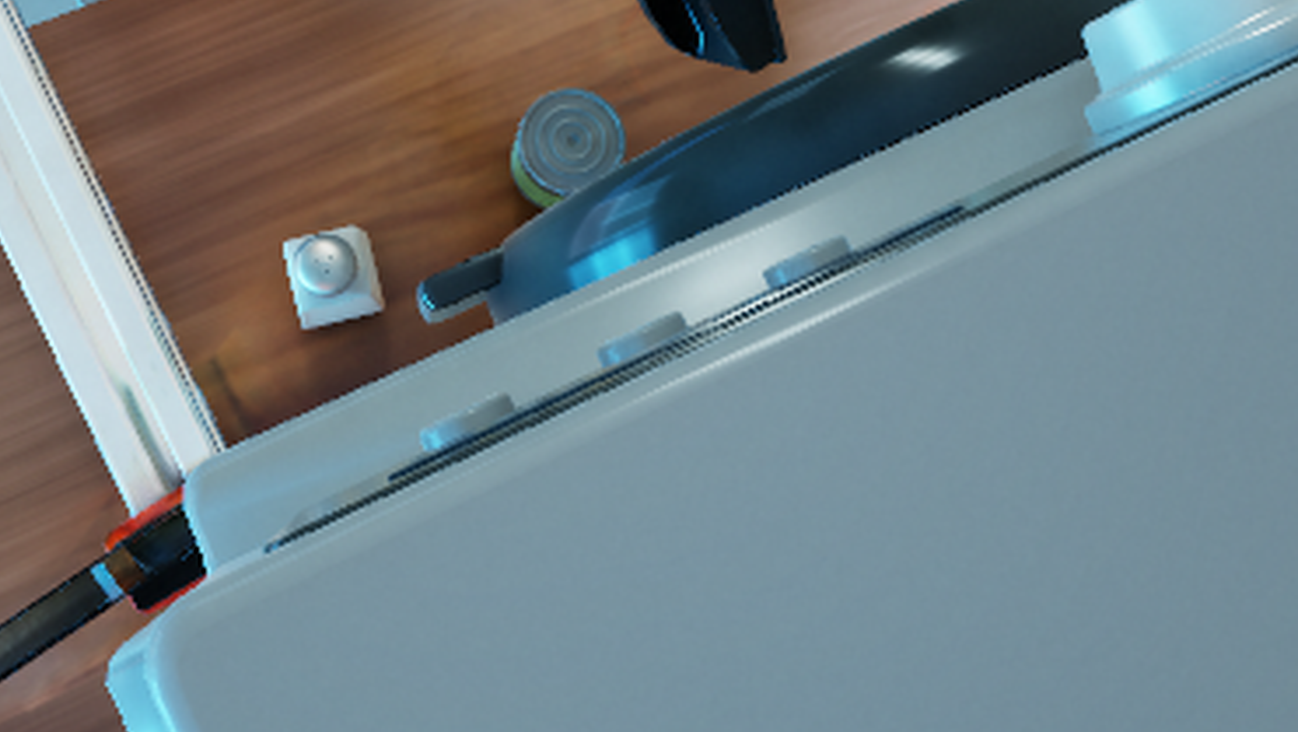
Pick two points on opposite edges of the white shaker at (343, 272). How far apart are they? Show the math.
Actual span ≈ 3.2 cm
Opposite edges: (294, 285), (373, 265)
Span in pixels = √((373 − 294)² + (285 − 265)²) = 81 px
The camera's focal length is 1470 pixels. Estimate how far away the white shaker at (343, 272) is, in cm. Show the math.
Distance = focal length × actual span ÷ span in pixels = 1470 × 3.2 ÷ 81 = 58.1 cm
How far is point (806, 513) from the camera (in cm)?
18.0
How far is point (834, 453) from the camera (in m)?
0.182
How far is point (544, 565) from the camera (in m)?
0.173
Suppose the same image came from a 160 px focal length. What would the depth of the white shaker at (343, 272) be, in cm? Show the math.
Distance = focal length × actual span ÷ span in pixels = 160 × 3.2 ÷ 81 = 6.3 cm
